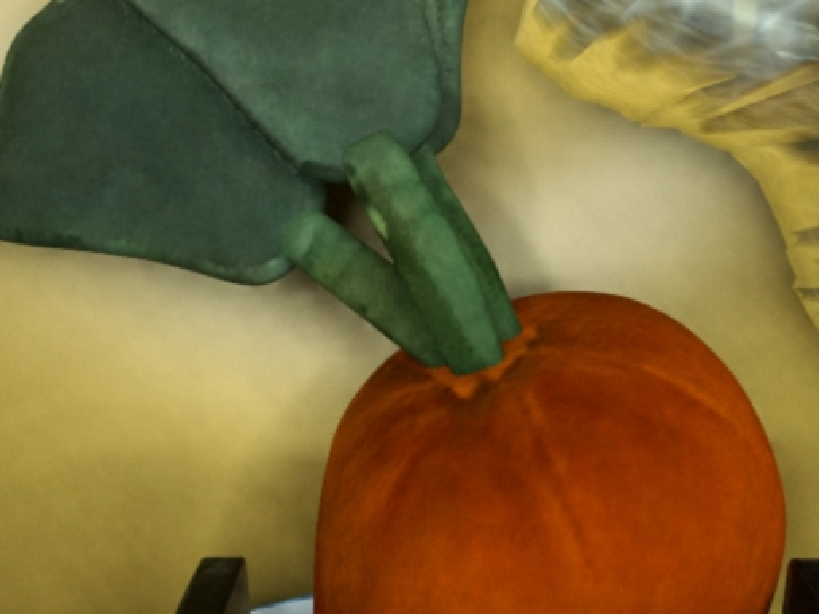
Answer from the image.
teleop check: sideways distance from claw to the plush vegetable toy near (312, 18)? 3.5 cm to the left
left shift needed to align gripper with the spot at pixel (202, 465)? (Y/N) Y
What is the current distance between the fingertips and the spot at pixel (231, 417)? about 6.7 cm
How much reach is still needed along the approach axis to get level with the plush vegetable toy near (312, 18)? about 1.7 cm
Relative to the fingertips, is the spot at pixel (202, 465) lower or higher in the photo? higher
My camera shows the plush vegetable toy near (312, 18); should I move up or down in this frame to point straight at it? up
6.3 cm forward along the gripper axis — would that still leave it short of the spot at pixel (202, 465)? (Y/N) N
